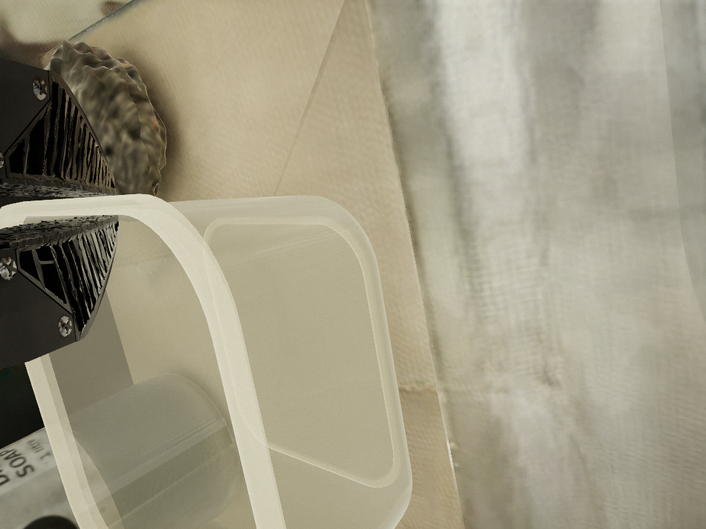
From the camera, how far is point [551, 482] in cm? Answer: 17.7 centimetres
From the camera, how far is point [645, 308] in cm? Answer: 14.8 centimetres
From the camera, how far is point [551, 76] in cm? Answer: 14.7 centimetres
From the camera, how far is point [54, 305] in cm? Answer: 13.9 centimetres
